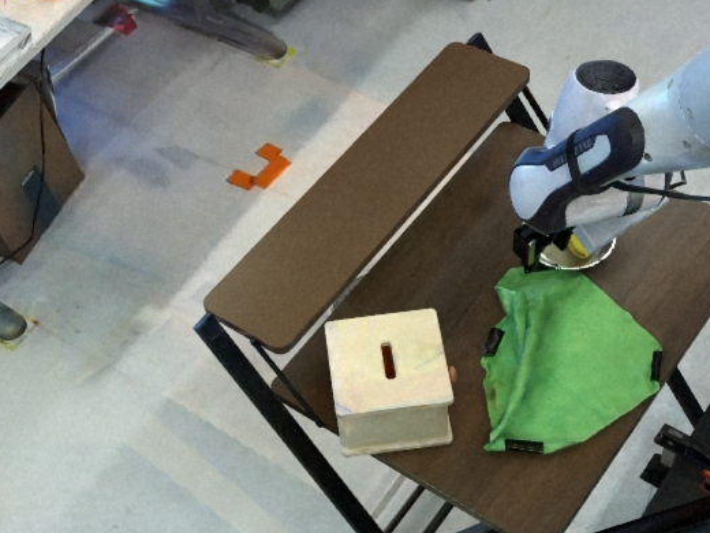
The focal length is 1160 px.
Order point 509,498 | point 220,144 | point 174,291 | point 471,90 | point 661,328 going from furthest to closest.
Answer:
point 220,144 → point 174,291 → point 471,90 → point 661,328 → point 509,498

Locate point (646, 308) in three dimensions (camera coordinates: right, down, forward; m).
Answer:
(0.412, 0.059, 1.672)

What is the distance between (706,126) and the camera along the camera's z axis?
42.70 inches

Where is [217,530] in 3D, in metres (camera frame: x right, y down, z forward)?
(-0.270, 0.521, 2.271)

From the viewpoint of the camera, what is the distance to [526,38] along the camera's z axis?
3130 mm

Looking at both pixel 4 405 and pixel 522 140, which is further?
pixel 4 405

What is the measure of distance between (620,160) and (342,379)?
499 mm

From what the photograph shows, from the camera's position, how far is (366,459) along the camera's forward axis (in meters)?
2.348

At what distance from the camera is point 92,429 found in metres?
2.445

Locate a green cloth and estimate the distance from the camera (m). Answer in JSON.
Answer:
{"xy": [576, 369], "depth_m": 1.613}

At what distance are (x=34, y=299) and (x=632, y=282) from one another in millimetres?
1515

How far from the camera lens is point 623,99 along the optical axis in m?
1.337

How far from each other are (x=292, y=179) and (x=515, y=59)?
2.271 ft

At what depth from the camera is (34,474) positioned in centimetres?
238.4

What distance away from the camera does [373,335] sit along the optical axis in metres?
1.541

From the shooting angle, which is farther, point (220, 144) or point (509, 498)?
point (220, 144)

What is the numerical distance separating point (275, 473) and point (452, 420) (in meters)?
0.846

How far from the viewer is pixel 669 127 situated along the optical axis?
1.130 meters

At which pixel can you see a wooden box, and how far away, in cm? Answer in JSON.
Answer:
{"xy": [388, 410], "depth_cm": 147.1}
